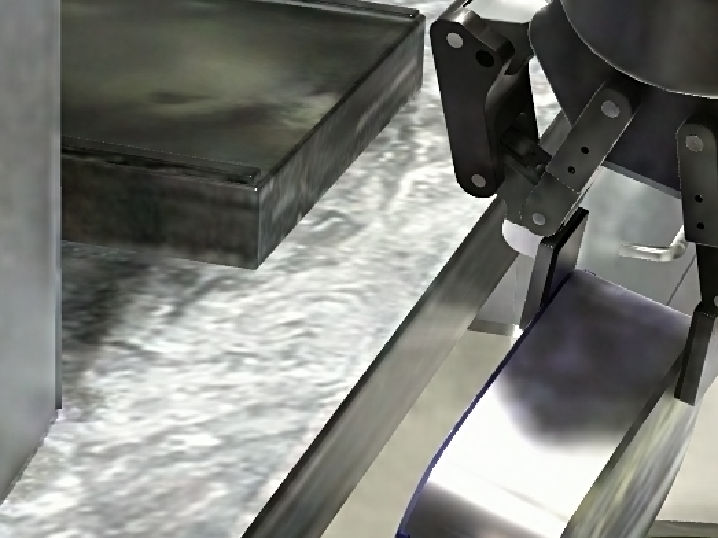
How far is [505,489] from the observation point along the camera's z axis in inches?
37.85

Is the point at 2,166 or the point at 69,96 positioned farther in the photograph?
the point at 69,96

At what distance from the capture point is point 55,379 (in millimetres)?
1136

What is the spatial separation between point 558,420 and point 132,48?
0.446 meters

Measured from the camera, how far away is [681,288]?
1.826m

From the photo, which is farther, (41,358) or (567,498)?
(41,358)

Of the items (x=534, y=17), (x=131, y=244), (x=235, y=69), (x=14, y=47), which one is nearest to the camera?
(x=534, y=17)

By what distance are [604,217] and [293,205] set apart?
1.079ft

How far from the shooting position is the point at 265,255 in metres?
1.270

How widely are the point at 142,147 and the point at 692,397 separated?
335mm

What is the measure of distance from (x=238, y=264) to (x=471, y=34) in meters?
0.311

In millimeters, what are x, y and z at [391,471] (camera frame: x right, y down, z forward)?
(13, 81, 1430)

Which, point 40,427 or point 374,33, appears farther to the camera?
point 374,33

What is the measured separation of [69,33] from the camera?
1396mm

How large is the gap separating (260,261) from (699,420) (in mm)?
214

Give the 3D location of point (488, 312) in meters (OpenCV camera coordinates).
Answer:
(0.052, 0.017, 1.439)

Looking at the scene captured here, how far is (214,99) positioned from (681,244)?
372 millimetres

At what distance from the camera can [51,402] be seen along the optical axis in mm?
1133

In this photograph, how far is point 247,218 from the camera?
1.255 meters

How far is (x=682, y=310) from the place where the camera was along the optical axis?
1840 millimetres

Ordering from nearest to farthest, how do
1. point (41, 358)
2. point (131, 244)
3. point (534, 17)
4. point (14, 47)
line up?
point (534, 17) < point (14, 47) < point (41, 358) < point (131, 244)

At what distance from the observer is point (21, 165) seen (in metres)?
1.061

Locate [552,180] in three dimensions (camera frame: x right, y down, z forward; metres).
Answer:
(0.054, -0.025, 0.986)
